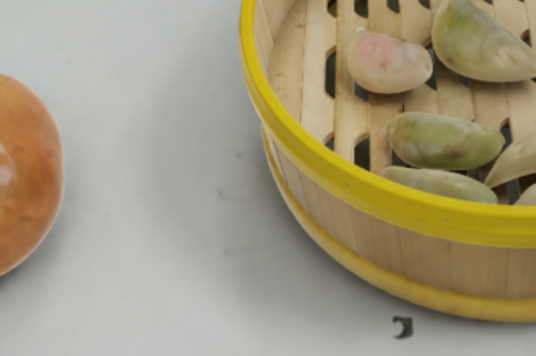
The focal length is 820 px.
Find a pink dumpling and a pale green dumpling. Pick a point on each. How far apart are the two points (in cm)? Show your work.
Pink dumpling: pixel (395, 61), depth ≈ 32.0 cm
Pale green dumpling: pixel (466, 48), depth ≈ 32.3 cm
Offset across the image ≈ 2.8 cm
Depth offset = 32.3 - 32.0 = 0.3 cm
Straight-line distance = √(offset across the image² + depth offset²) = √(2.8² + 0.3²) = 2.8 cm
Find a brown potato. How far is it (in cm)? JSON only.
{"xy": [6, 151], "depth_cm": 30.3}
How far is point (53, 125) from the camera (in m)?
0.335
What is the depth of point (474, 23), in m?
0.320
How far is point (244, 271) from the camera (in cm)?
32.5
